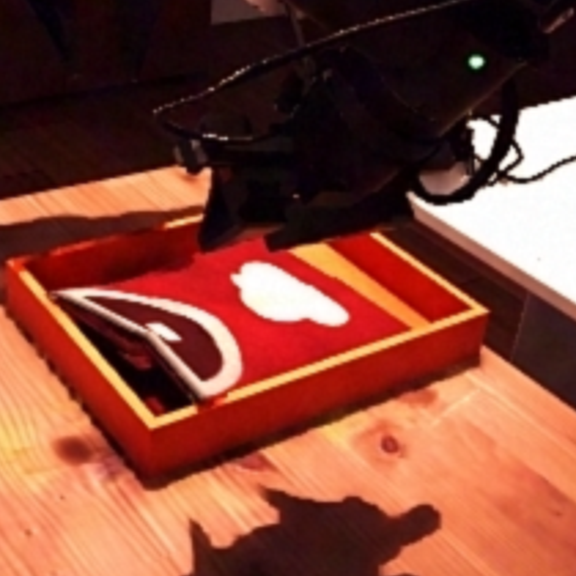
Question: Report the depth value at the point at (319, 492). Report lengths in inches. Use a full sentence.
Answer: From the viewpoint of this photo, the point at (319, 492) is 25.6 in away.

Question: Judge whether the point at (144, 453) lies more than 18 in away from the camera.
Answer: yep

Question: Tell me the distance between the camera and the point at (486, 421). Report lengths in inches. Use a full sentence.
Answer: Along the camera's viewing axis, the point at (486, 421) is 28.6 in out.

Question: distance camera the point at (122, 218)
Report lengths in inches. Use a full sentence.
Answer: The point at (122, 218) sits 35.8 in from the camera.

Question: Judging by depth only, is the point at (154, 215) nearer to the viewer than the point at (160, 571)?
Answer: nope

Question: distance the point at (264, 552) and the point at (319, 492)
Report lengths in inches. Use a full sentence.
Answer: The point at (264, 552) and the point at (319, 492) are 2.4 in apart.

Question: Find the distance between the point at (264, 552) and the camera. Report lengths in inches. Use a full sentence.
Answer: The range from the camera to the point at (264, 552) is 23.7 in.

